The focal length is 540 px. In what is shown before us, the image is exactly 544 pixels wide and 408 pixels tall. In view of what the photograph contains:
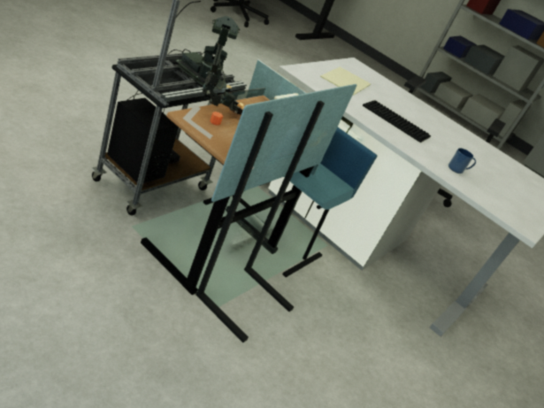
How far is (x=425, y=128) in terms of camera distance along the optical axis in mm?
2848

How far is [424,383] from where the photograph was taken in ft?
7.959

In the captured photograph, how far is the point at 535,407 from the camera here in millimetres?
2549

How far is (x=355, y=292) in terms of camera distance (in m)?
2.758

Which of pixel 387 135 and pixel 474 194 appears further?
pixel 387 135

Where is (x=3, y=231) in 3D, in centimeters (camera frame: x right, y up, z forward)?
(-112.7, -11.5, 228.8)

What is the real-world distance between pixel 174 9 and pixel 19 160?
1.175m

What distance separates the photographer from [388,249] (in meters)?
3.086

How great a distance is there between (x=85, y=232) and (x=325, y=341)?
1.183m

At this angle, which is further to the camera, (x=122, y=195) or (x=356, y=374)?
(x=122, y=195)

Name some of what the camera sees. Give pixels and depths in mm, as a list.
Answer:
- blue mug (457, 163): 2512 mm
- black keyboard (418, 134): 2706 mm

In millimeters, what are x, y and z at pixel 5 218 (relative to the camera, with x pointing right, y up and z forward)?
(-1149, -61, 2350)

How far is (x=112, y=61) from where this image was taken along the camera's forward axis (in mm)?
3839

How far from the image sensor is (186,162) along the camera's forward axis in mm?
2848

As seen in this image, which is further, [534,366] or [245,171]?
[534,366]

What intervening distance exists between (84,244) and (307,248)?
107.9 centimetres

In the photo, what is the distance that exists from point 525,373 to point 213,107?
2009mm

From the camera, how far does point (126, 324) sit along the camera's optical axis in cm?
213.1
